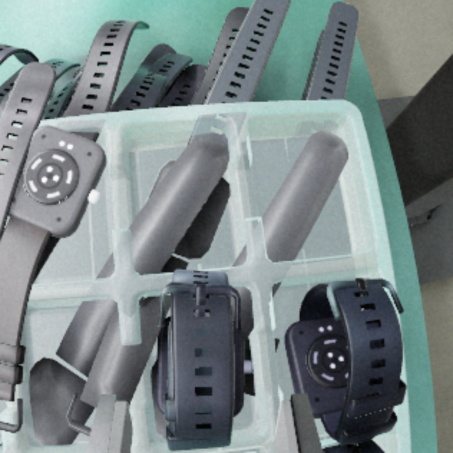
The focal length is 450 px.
* **d(the buckled watch at <211, 363>, the watch at <37, 86>):** 0.146 m
* **closer to camera (the watch at <37, 86> vs the buckled watch at <211, 363>):** the buckled watch
* **the buckled watch at <211, 363> measured width:** 0.037 m
* **real length of the buckled watch at <211, 363>:** 0.064 m
